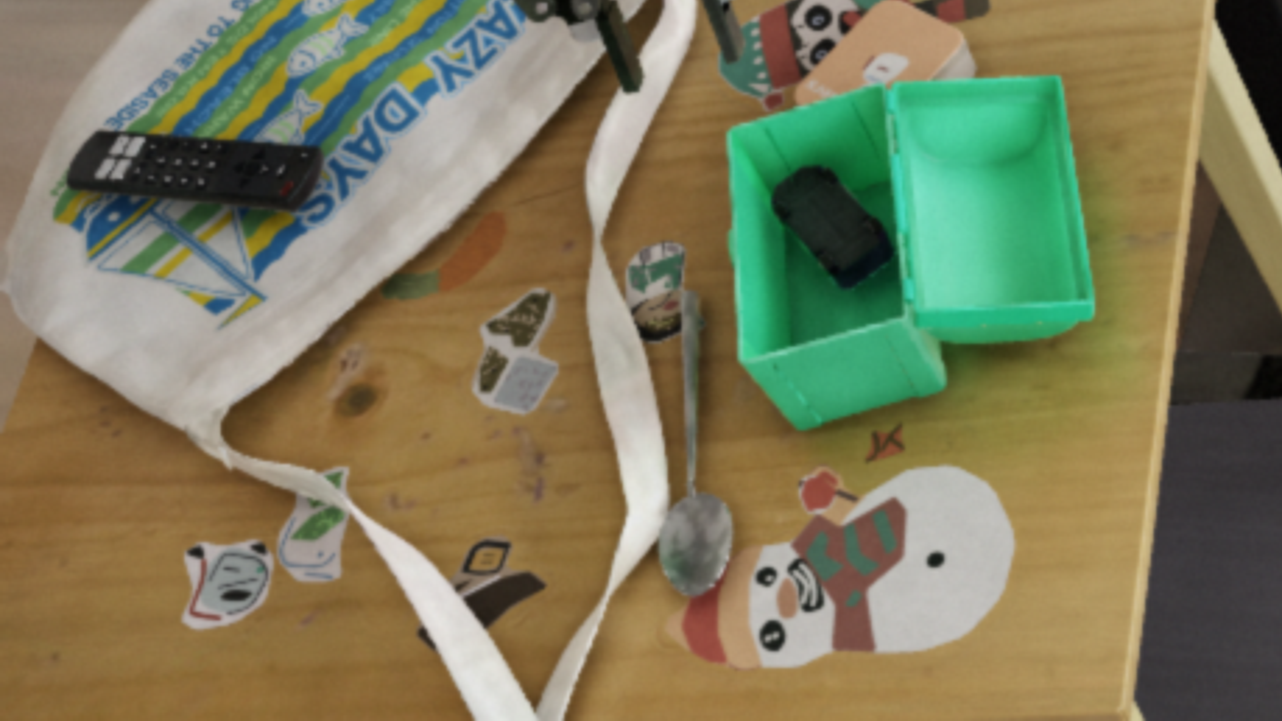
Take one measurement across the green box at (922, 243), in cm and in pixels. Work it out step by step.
Physical span ≈ 15.4 cm
Endpoints: (734, 273), (1083, 219)
Span in pixels = √((1083 - 734)² + (273 - 219)²) = 353 px
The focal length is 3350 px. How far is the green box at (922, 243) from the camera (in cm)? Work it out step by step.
Distance = focal length · physical span / span in pixels = 3350 · 15.4 / 353 = 146.1 cm
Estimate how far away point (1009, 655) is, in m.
1.36
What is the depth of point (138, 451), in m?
1.60
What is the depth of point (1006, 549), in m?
1.39
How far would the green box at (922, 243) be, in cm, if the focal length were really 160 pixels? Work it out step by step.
Distance = focal length · physical span / span in pixels = 160 · 15.4 / 353 = 7.0 cm
